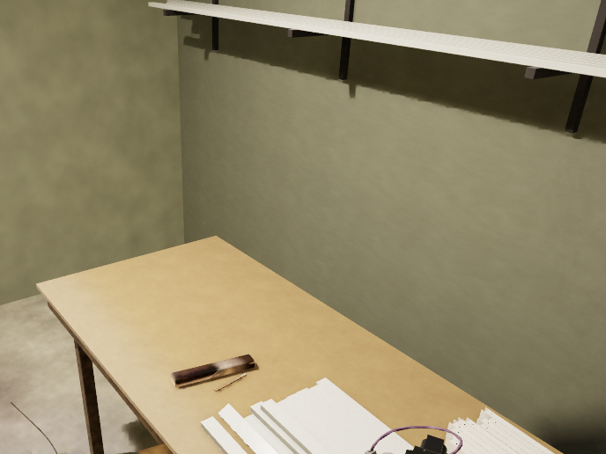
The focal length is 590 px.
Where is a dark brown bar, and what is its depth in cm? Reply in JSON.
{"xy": [215, 368], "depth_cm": 190.7}
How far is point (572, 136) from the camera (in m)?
1.994
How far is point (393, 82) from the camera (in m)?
2.548
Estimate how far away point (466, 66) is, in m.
2.247
